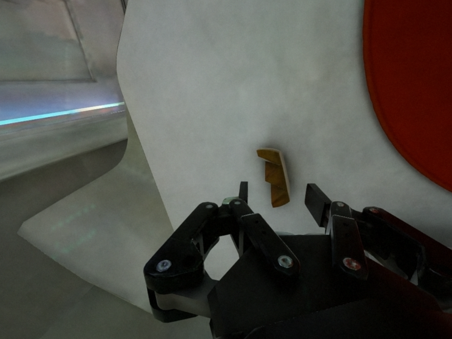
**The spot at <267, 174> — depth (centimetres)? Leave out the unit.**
19.9

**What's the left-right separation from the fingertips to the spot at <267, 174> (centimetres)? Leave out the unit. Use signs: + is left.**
0.6

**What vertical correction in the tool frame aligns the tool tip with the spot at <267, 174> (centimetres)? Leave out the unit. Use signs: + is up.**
0.5

